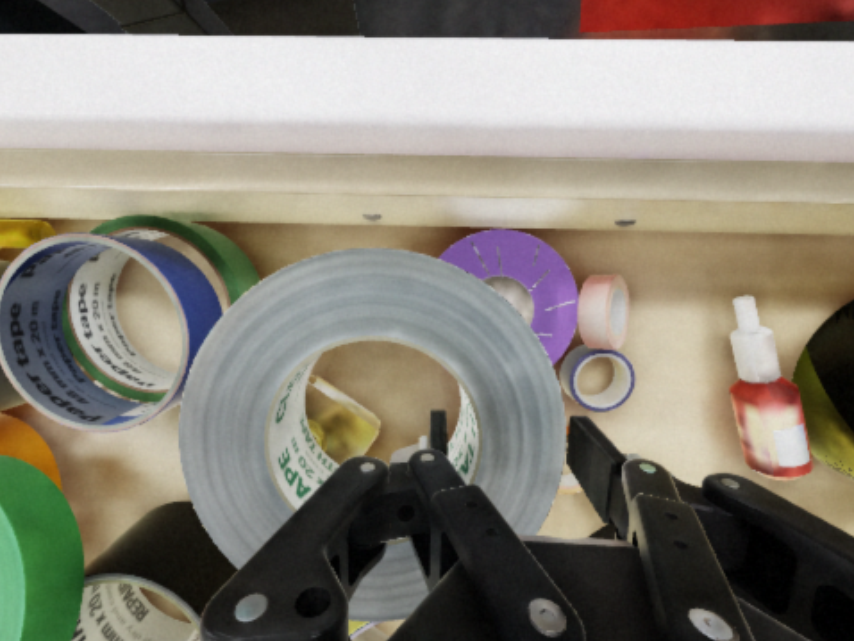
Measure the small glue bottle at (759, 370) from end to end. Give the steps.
True size ~ 9.1 cm
Endpoints: (743, 296), (784, 480)
Apparent size = sqrt((784 - 743)**2 + (480 - 296)**2) = 189 px
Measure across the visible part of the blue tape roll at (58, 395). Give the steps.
True size ~ 8.4 cm
Endpoints: (53, 419), (140, 237)
Apparent size = sqrt((140 - 53)**2 + (419 - 237)**2) = 202 px
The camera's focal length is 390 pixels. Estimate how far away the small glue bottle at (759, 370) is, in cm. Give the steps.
Distance = focal length * true size / apparent size = 390 * 9.1 / 189 = 18.8 cm
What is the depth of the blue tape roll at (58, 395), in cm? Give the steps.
Distance = focal length * true size / apparent size = 390 * 8.4 / 202 = 16.2 cm
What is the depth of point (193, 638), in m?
0.23
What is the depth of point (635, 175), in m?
0.11
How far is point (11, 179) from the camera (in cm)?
11.8
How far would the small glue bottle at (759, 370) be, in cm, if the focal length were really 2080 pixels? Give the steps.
Distance = focal length * true size / apparent size = 2080 * 9.1 / 189 = 100.1 cm
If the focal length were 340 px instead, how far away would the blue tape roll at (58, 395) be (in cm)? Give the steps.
Distance = focal length * true size / apparent size = 340 * 8.4 / 202 = 14.1 cm
